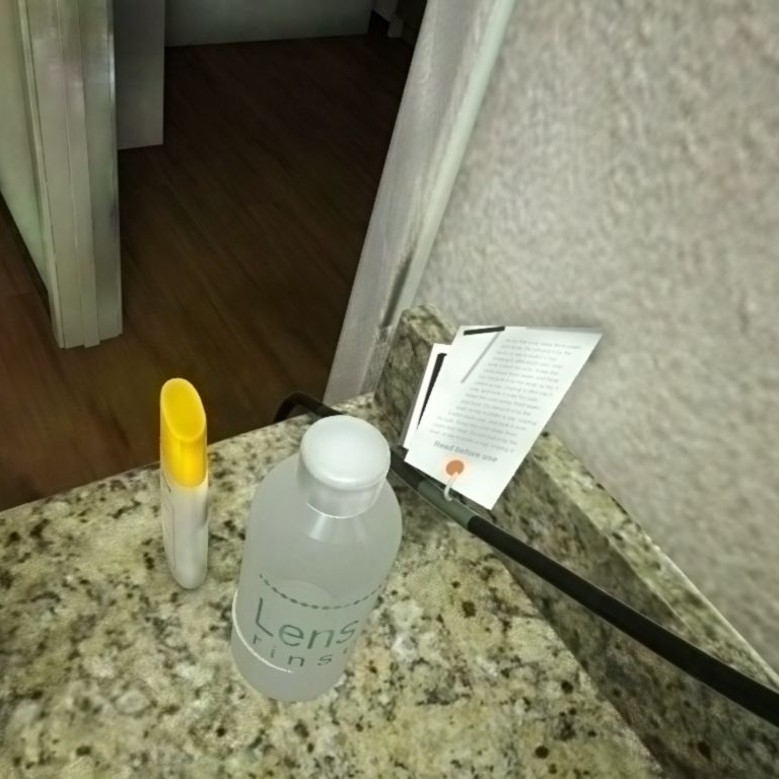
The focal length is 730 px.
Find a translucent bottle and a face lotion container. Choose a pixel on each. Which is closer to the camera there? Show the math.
Translucent bottle: at (340, 576), depth ≈ 24.8 cm
Face lotion container: at (192, 554), depth ≈ 33.8 cm
Compare the depths: 24.8 < 33.8
Closer: translucent bottle
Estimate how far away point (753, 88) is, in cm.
24.8
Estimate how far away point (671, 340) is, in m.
0.30
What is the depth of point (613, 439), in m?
0.34
